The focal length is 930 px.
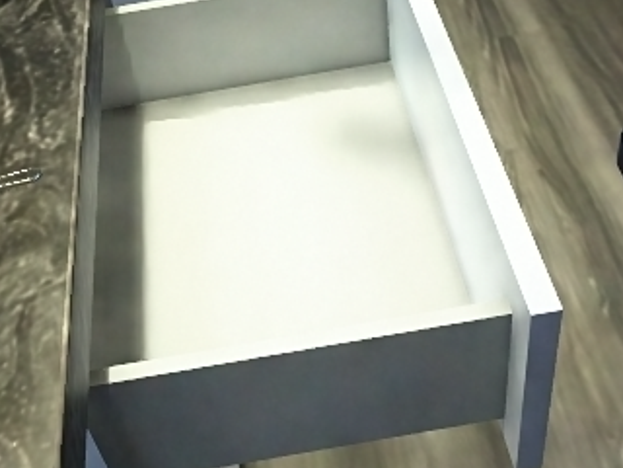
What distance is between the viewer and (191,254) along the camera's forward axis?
0.764 m

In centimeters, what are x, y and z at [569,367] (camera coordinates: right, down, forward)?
(40.7, 21.0, 147.5)

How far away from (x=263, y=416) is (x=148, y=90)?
1.369 feet

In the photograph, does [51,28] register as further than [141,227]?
No

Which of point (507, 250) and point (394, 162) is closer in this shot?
point (507, 250)

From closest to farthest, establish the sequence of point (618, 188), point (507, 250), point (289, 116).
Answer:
point (507, 250), point (289, 116), point (618, 188)

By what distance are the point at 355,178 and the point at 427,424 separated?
0.822 ft

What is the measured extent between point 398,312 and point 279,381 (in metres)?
0.152

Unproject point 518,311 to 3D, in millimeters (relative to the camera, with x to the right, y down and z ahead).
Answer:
(120, 45, 541)

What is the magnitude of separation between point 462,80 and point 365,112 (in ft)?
0.695

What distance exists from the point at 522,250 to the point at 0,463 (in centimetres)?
30.6

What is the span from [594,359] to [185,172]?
0.891 m

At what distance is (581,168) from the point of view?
5.852 ft

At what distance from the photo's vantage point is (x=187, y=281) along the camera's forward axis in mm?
743

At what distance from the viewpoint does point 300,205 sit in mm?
790

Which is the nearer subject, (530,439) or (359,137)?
(530,439)

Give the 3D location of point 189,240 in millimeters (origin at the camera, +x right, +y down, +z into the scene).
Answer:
(-101, 6, 775)

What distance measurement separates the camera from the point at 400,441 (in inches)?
55.70

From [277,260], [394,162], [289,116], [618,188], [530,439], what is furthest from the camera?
[618,188]

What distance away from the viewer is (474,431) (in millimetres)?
1413

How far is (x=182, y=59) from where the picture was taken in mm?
885

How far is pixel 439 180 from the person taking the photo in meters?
0.747

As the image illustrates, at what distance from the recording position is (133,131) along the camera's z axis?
88.5 cm
